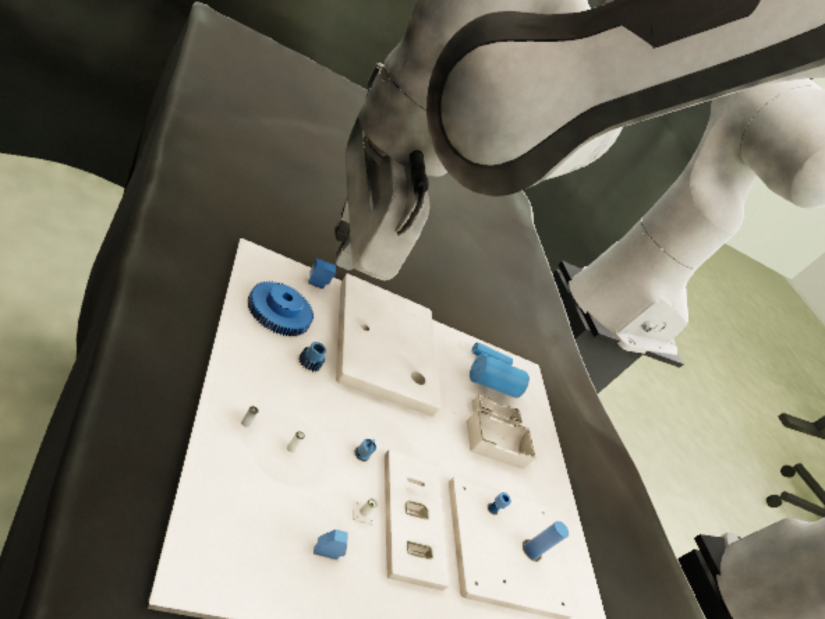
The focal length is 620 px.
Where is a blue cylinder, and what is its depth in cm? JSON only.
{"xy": [530, 547], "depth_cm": 53.6}
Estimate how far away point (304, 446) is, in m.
0.50
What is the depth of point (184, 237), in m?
0.59
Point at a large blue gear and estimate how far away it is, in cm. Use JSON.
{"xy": [284, 306], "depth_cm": 55.9}
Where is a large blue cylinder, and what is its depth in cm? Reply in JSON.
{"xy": [492, 368], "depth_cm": 65.5}
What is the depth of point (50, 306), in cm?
137.4
